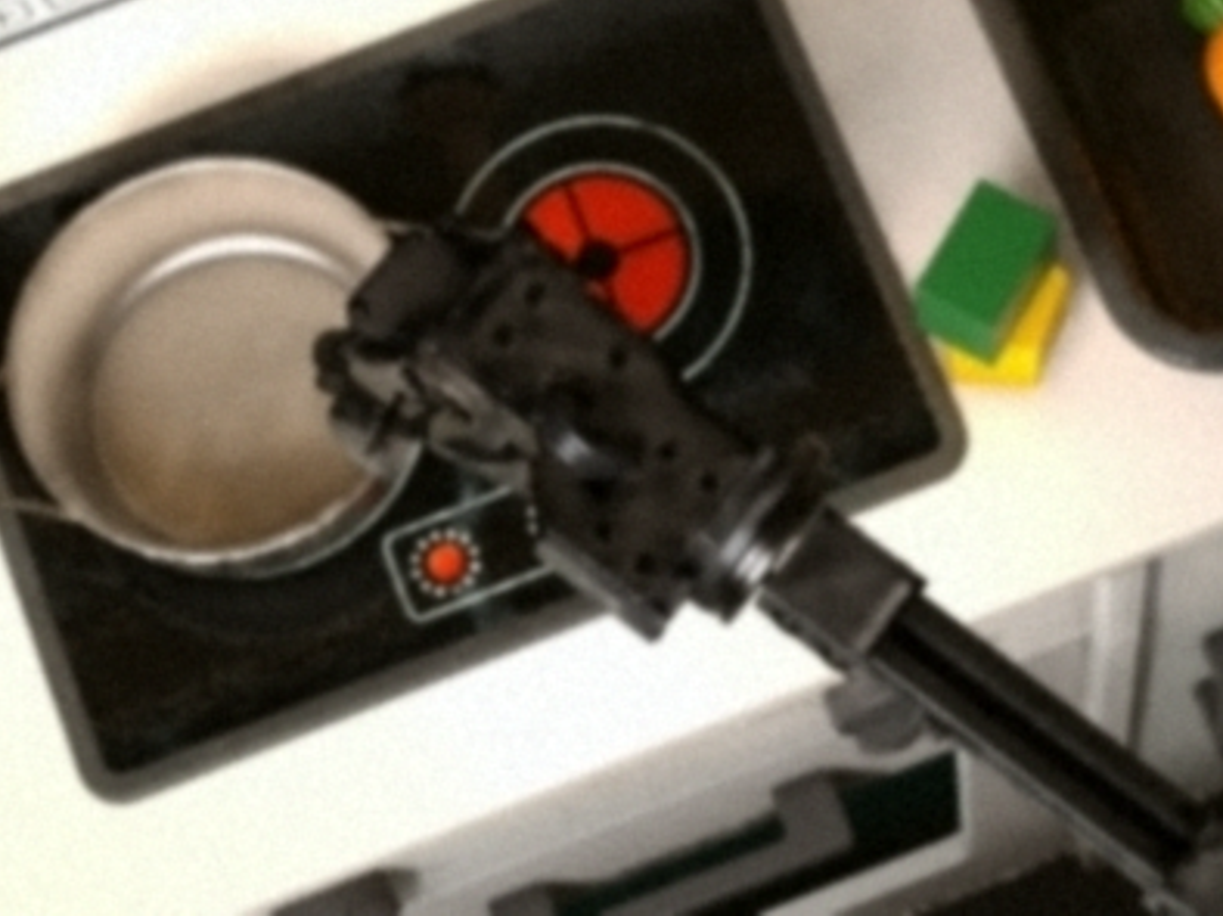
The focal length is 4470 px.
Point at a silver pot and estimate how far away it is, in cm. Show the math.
Location: (159, 408)
Edges: (143, 555), (285, 164)
Apparent size = √((285 - 143)² + (555 - 164)²) = 416 px
True size ≈ 12.2 cm
Depth = focal length × true size / apparent size = 4470 × 12.2 / 416 = 131.1 cm
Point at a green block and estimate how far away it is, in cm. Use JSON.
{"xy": [976, 281], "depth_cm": 126.2}
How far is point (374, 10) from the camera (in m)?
1.385
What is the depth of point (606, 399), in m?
1.012
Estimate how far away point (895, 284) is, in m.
1.341
